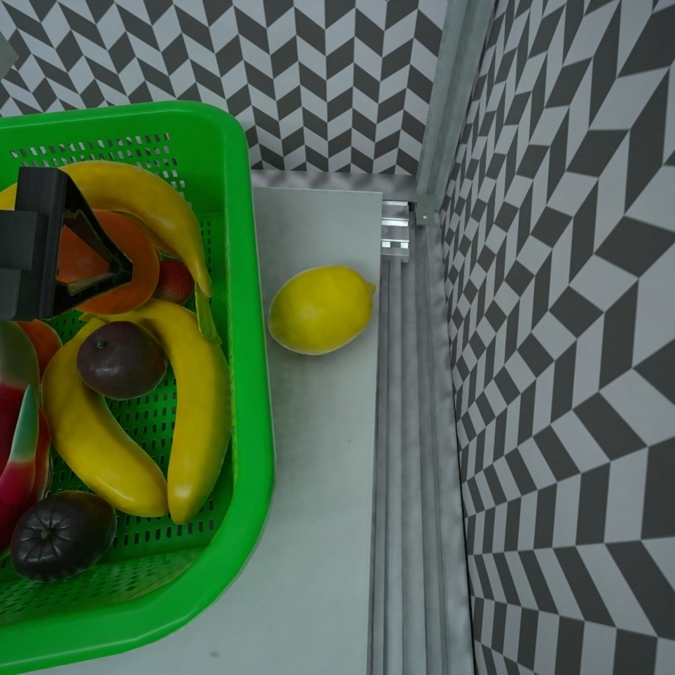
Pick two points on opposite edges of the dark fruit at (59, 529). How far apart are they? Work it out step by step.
Real span ≈ 4.5 cm
Opposite edges: (45, 497), (78, 572)
Span in pixels = √((78 − 45)² + (572 − 497)²) = 82 px
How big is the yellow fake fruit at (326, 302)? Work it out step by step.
Real span ≈ 7.5 cm
Opposite edges: (290, 349), (353, 269)
Span in pixels = √((353 − 290)² + (349 − 269)²) = 102 px
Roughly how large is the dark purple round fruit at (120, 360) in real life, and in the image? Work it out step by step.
Real span ≈ 5.5 cm
Opposite edges: (92, 332), (151, 391)
Span in pixels = √((151 − 92)² + (391 − 332)²) = 83 px
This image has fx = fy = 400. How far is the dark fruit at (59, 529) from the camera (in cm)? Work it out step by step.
Distance = focal length × real span / span in pixels = 400 × 4.5 / 82 = 22.0 cm
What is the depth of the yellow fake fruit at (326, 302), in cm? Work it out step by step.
Distance = focal length × real span / span in pixels = 400 × 7.5 / 102 = 29.4 cm
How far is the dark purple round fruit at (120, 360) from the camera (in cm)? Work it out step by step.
Distance = focal length × real span / span in pixels = 400 × 5.5 / 83 = 26.5 cm
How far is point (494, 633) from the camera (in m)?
0.24
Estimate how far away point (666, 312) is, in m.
0.12
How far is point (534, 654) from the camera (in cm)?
18.8
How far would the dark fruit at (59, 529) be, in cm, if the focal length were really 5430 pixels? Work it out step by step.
Distance = focal length × real span / span in pixels = 5430 × 4.5 / 82 = 298.0 cm
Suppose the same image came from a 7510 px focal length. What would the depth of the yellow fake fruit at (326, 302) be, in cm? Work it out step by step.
Distance = focal length × real span / span in pixels = 7510 × 7.5 / 102 = 552.2 cm
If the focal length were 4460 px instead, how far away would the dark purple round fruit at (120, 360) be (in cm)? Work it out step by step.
Distance = focal length × real span / span in pixels = 4460 × 5.5 / 83 = 295.5 cm
